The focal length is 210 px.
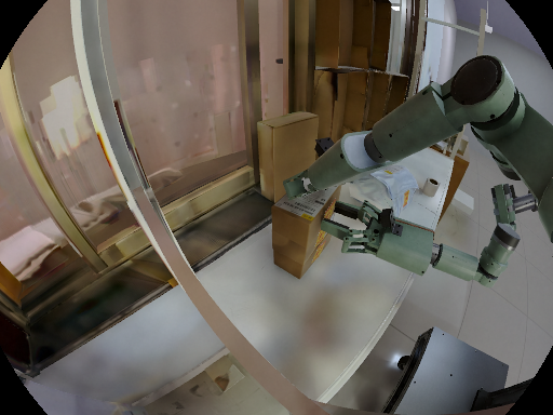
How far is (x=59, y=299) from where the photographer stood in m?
0.318

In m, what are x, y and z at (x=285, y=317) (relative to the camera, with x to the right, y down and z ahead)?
(0.019, 0.226, 0.399)

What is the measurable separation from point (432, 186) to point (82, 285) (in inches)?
46.67

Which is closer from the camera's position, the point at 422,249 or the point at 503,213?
the point at 422,249

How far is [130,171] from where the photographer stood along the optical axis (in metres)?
0.257

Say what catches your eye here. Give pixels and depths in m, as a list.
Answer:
- brown box [291,246]: 0.410 m
- open carton [378,96]: 0.869 m

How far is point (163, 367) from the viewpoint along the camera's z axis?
583 mm

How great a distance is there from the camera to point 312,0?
0.413 m

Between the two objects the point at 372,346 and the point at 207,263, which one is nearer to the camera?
the point at 372,346

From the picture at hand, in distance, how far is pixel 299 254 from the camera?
40.8cm

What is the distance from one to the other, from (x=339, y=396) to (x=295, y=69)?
1.399 metres

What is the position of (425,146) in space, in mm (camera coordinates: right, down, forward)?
(130, -54, 150)

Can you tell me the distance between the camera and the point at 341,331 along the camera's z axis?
0.368 meters

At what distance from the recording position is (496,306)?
2.877 ft

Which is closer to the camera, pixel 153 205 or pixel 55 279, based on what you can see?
pixel 153 205

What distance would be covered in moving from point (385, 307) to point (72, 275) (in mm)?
791

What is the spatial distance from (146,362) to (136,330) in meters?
0.235

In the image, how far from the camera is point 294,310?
1.344 ft
